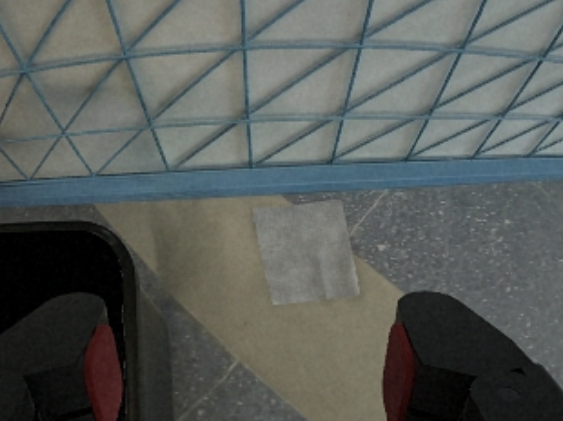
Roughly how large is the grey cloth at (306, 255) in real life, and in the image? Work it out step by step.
True span ≈ 13.3 cm
Endpoints: (297, 205), (315, 301)
Span in the image = √((315 − 297)² + (301 − 205)²) = 98 px
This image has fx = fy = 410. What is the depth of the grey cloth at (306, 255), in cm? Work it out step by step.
Distance = focal length × true span / span in the image = 410 × 13.3 / 98 = 55.6 cm
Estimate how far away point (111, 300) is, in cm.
45.6
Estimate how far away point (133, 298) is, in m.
0.274
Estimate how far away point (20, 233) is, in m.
0.297
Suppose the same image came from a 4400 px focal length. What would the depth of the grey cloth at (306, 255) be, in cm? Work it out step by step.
Distance = focal length × true span / span in the image = 4400 × 13.3 / 98 = 597.1 cm
